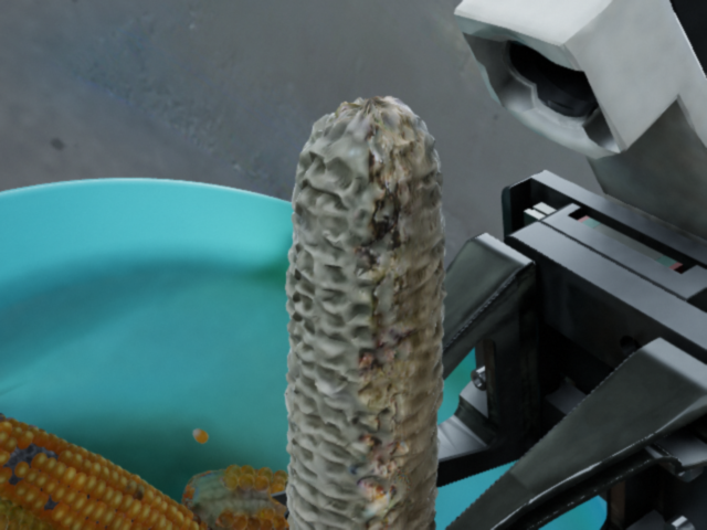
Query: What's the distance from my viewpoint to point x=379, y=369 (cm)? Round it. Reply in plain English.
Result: From the look of it, point x=379, y=369 is 14 centimetres from the camera.
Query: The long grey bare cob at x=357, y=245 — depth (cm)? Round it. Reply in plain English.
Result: The long grey bare cob at x=357, y=245 sits 13 centimetres from the camera.
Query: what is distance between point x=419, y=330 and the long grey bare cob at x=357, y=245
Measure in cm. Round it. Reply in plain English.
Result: The actual distance between point x=419, y=330 and the long grey bare cob at x=357, y=245 is close to 2 centimetres.
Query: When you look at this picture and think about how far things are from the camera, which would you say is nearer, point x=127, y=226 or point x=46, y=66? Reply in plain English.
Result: Weighing point x=127, y=226 against point x=46, y=66 for camera distance, the nearer is point x=127, y=226.
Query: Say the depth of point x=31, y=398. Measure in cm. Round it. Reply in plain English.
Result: Point x=31, y=398 appears at a camera distance of 35 centimetres.
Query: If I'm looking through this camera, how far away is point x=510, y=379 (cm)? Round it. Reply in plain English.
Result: The range from the camera to point x=510, y=379 is 21 centimetres.
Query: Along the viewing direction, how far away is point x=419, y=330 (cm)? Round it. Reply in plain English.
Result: From the look of it, point x=419, y=330 is 14 centimetres from the camera.
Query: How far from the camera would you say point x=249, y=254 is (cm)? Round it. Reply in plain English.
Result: The distance between the lens and point x=249, y=254 is 32 centimetres.
